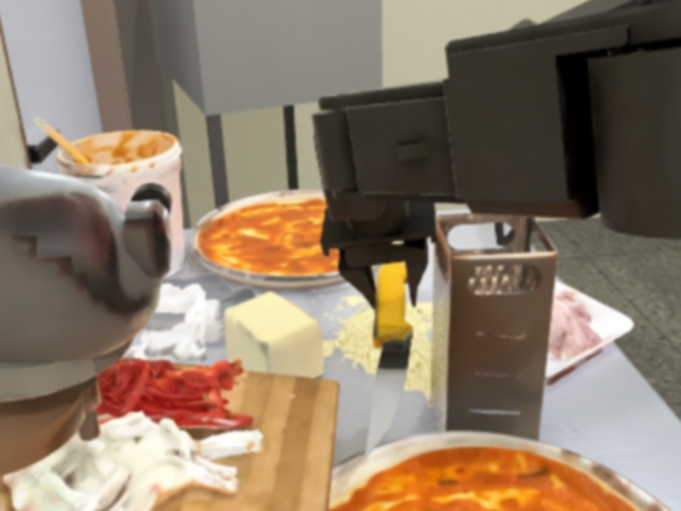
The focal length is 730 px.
From the camera, how far is the metal box grater at (491, 368)? Measure in cm. No need to be exact. Leave out the unit.
70
From where this photo was taken, how far away is the point at (473, 377)? Measure in cm. No need to be exact. Leave out the unit.
70
Estimate, in the real 3D scene, the distance from the yellow handled knife at (392, 339) to the metal box grater at (491, 368). Measure in cm. No need to be exact. Leave out the unit.
11
Tell me which of the point at (425, 133) and the point at (456, 488) is more distant from the lens.
point at (456, 488)
Say the depth of the yellow handled knife at (392, 339). Measure in cm. No need to be exact. Leave out the unit.
66
Is the point at (418, 186) nearer to the camera than the point at (83, 275), or the other way round?
point at (83, 275)
Camera distance of the point at (232, 278)? Measure in cm. No need to be exact. Leave out the unit.
106
what is distance of the point at (521, 23) to the camera
Measure in cm. No need to be exact. Leave out the unit.
118
